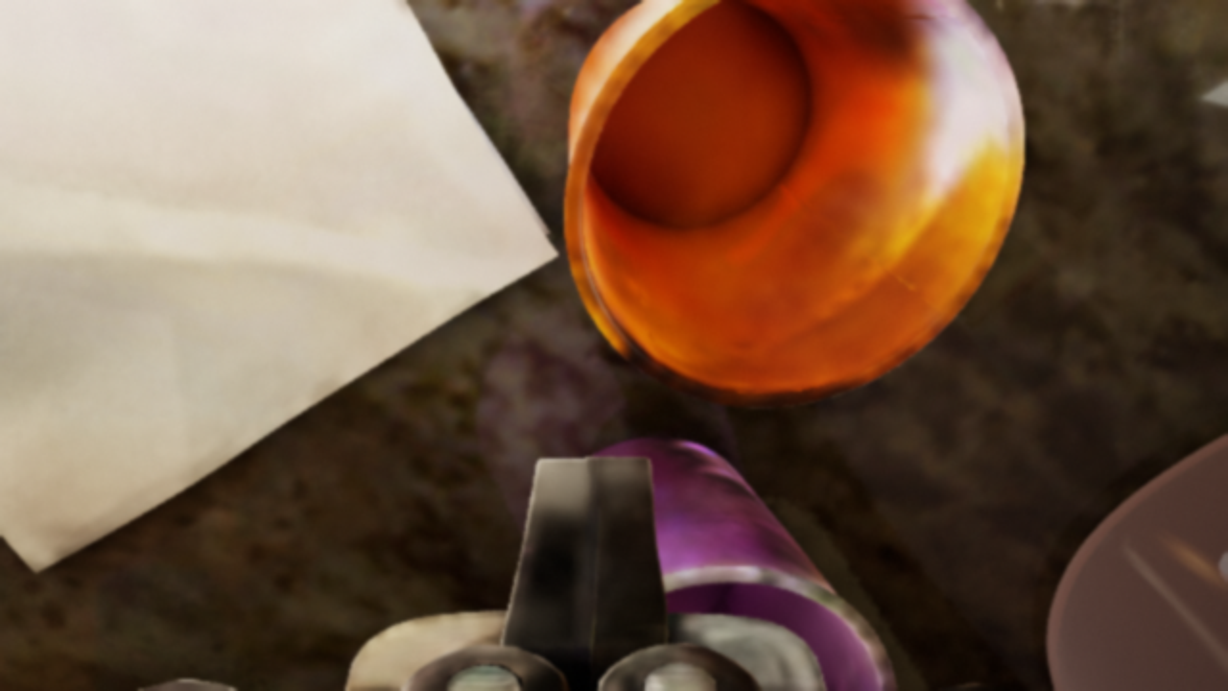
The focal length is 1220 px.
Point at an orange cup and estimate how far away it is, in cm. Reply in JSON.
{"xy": [856, 208], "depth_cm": 26.1}
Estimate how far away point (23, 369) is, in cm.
28.3
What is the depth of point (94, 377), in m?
0.29
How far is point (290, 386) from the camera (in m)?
0.29
